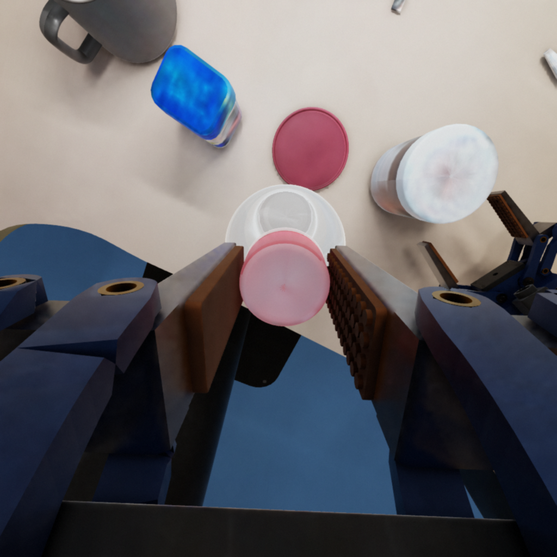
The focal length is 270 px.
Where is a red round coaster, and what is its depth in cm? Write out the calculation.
Position in the image: (301, 153)
Edges: (274, 137), (347, 157)
Size in the image = √((347 − 274)² + (157 − 137)²) = 76 px
Real size ≈ 9.2 cm
Depth = focal length × real size ÷ size in the image = 270 × 9.2 ÷ 76 = 32.7 cm
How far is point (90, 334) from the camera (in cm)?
2.7
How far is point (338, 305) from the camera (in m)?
0.076
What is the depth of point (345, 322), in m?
0.068
